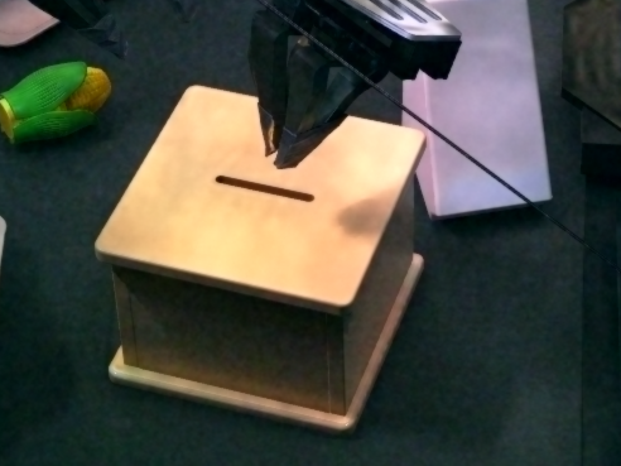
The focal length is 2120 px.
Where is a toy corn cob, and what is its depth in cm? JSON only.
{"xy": [41, 87], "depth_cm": 137.8}
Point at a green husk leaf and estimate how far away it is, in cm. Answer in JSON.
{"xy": [52, 120], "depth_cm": 137.9}
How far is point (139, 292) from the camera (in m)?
1.195
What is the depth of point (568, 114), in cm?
142.4
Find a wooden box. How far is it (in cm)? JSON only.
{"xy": [226, 245], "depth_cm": 117.3}
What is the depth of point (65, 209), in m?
1.357
